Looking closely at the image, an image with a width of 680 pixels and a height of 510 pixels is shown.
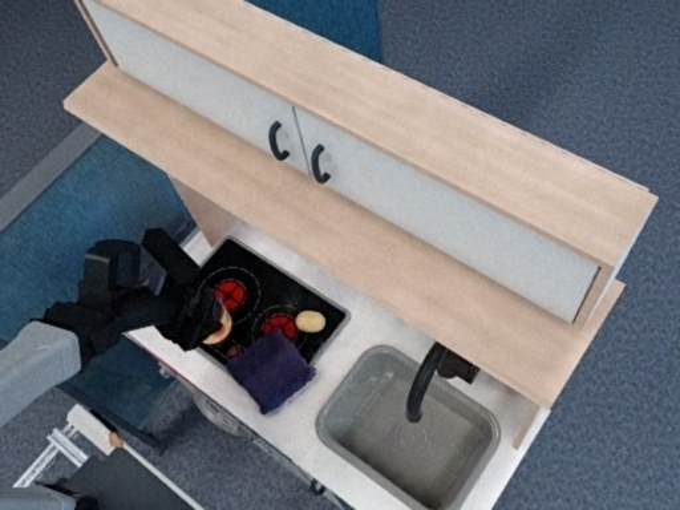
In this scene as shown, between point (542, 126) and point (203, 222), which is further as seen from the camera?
point (542, 126)

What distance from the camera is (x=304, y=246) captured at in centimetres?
65.6

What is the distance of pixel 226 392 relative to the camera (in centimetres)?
103.8

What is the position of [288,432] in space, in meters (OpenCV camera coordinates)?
(-0.076, 0.262, 0.998)

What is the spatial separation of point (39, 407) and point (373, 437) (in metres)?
1.082

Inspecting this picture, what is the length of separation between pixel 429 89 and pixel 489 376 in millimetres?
561

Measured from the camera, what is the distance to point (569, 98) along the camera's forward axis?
2.007 metres

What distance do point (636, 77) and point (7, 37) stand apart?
6.993ft

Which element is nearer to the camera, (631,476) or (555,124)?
(631,476)

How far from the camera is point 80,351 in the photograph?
778 mm

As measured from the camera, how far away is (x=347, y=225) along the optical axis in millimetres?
662

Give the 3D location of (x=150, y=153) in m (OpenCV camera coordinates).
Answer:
(-0.206, -0.110, 0.734)

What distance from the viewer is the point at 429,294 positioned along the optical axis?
2.025 feet

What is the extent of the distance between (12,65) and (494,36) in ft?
5.394

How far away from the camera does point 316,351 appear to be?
1049 mm

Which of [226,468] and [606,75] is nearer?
[226,468]

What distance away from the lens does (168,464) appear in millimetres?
1627
